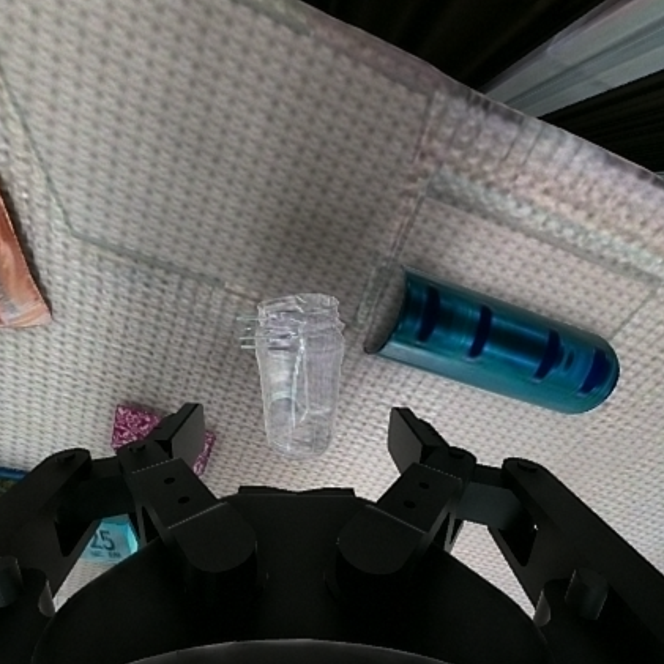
gripper advance needed to reach the clear plastic container located at (294, 332): 54 millimeters
the clear plastic container located at (294, 332) lateral displacement from the jaws: Left by 2 millimeters
TCP to the teal half cylinder located at (510, 341) along tool axis: 73 millimeters
Vertical direction from the gripper's centerline to the teal half cylinder located at (510, 341) in wrist view: Up
fingertip proximity winner the surface at (625, 92) vs the surface at (229, 160): The surface at (229, 160)
fingers-to-clear plastic container located at (294, 332) vertical offset, gripper frame: Up by 33 millimeters
the teal half cylinder located at (510, 341) left or right of hand: Right
